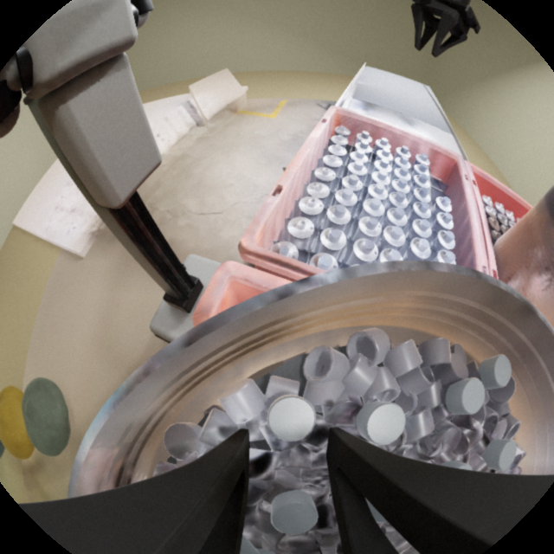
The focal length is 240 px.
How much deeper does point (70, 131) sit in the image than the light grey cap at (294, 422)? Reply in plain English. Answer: Point (70, 131) sits 153 mm further back.
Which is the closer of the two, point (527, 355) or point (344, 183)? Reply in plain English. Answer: Point (527, 355).
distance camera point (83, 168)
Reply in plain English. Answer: I'd say 287 mm.
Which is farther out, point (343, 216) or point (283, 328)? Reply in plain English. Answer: Point (343, 216) is the farther one.
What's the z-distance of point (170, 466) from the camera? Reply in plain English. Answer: 65 mm, roughly.
